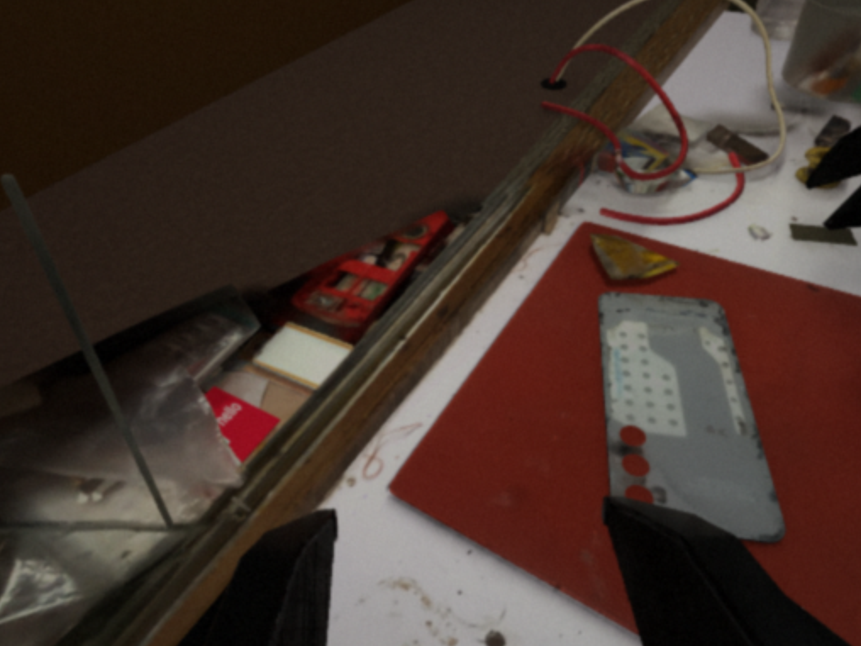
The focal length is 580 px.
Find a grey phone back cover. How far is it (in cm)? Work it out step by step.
Position in the image: (688, 363)
Endpoints: (605, 423), (754, 413)
Size in the image = √((754 − 605)² + (423 − 413)²) = 149 px
Real size ≈ 7.5 cm
Distance = focal length × real size ÷ size in the image = 580 × 7.5 ÷ 149 = 29.2 cm
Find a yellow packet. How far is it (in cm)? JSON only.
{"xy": [633, 265], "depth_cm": 37.4}
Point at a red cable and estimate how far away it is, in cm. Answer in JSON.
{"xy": [619, 216], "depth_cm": 42.3}
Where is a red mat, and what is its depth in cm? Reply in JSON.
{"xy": [529, 473], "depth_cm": 27.9}
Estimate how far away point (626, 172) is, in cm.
44.1
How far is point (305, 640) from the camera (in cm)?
7.6
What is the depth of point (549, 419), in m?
0.301
